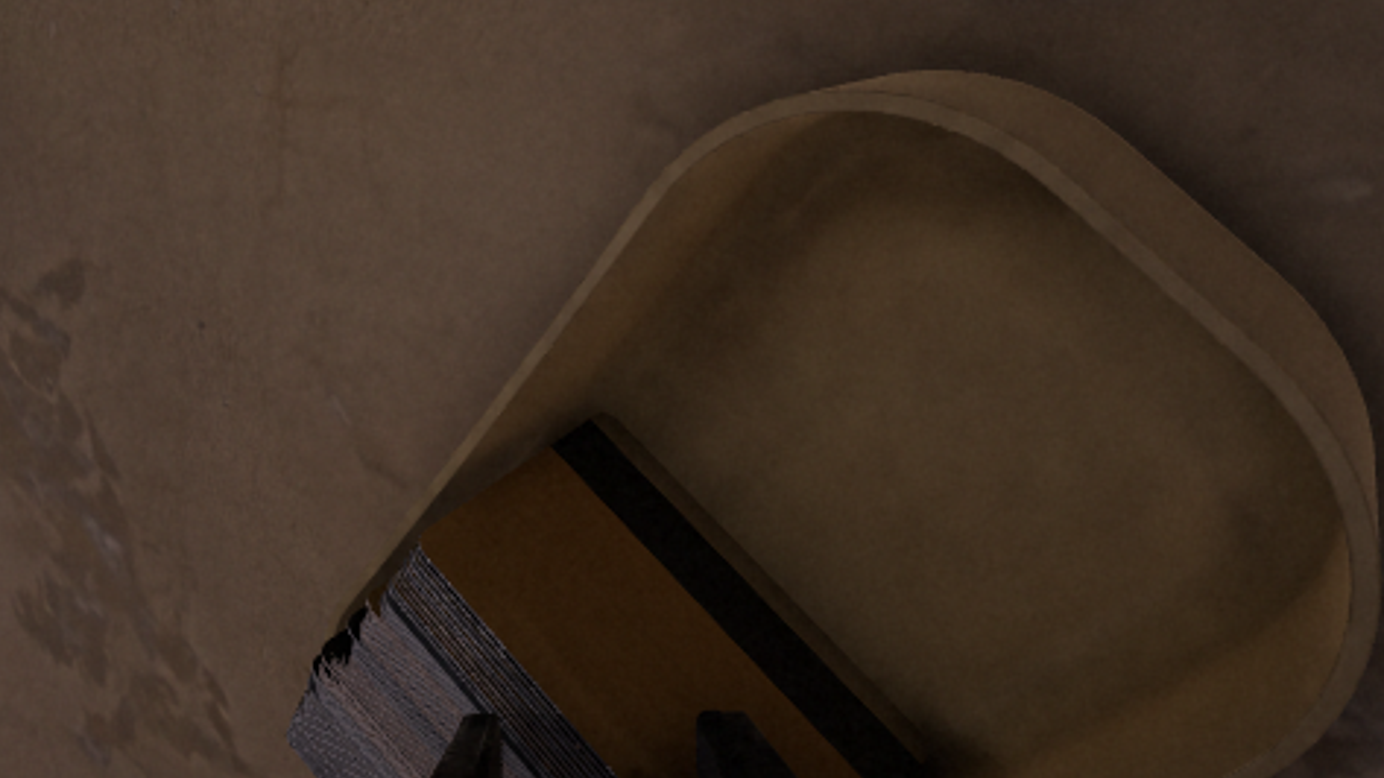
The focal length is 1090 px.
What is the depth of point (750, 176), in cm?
17.4
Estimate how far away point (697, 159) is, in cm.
14.4
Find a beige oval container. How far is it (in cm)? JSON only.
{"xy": [981, 460], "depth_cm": 17.7}
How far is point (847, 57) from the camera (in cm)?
17.5
